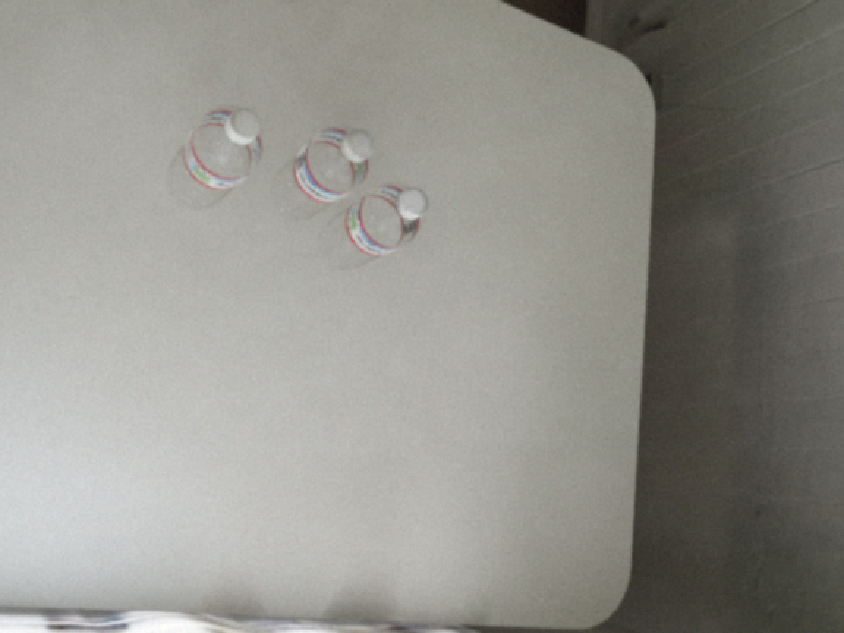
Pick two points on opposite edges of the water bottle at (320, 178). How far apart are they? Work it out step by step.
True size ≈ 6.2 cm
Edge pixels: (298, 151), (339, 200)
Apparent size = √((339 - 298)² + (200 - 151)²) = 64 px
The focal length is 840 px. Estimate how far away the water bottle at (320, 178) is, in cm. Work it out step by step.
Distance from the camera = focal length · true size / apparent size = 840 · 6.2 / 64 = 81.4 cm
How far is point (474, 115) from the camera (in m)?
1.078
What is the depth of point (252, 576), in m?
0.862
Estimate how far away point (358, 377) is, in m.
0.950
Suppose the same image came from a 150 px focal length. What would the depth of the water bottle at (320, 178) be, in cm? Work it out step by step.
Distance from the camera = focal length · true size / apparent size = 150 · 6.2 / 64 = 14.5 cm
